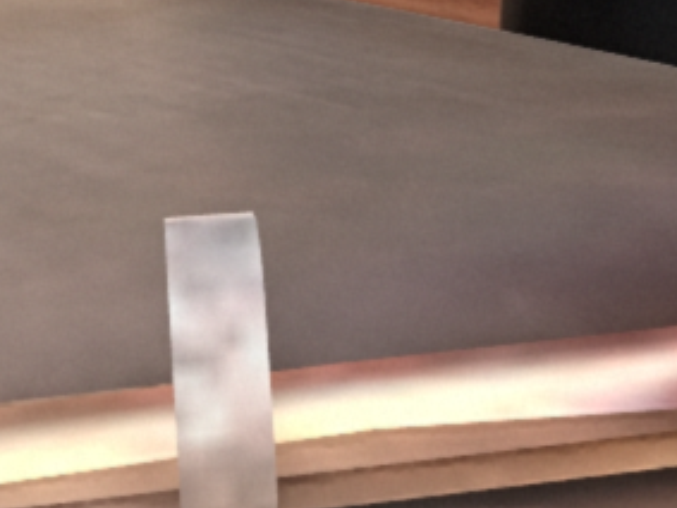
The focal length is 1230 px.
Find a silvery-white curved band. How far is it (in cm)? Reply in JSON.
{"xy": [240, 478], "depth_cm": 15.9}
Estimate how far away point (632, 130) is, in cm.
31.9
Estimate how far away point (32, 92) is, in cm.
34.3
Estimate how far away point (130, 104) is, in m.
0.34
